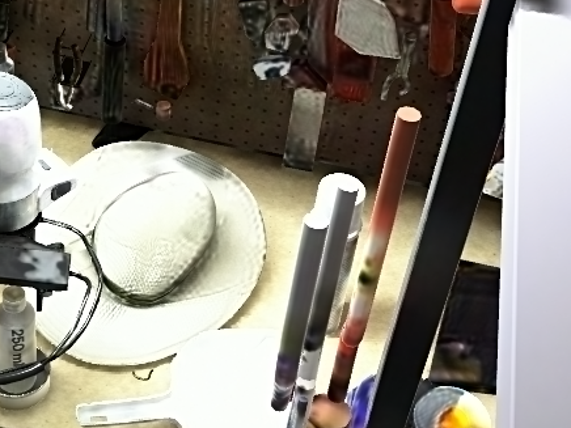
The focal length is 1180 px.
**Question:** Does point column 66, row 401 fall at a range of less than 84 centimetres from the camera?
**Answer:** No.

**Question:** How far back from the lens is point column 187, row 72? Roughly is fine. Reply in plain English.
**Answer:** Point column 187, row 72 sits about 184 centimetres away.

**Question:** Does point column 443, row 217 fall at a range of less than 200 centimetres from the camera?
**Answer:** Yes.

**Question:** Point column 271, row 351 vs point column 491, row 73: is the first one nearer the camera?
**Answer:** No.

**Question:** Tell me how far into the scene point column 250, row 284 sits, measured from the camera. Roughly is fine. Reply in plain English.
**Answer:** The depth is 170 centimetres.

**Question:** 300 centimetres — is point column 157, row 166 closer than that to the camera?
**Answer:** Yes.

**Question:** Give an estimate of the distance between point column 250, row 284 and point column 187, row 72. Roughly is fine. Reply in plain English.
**Answer:** Around 37 centimetres, point to point.

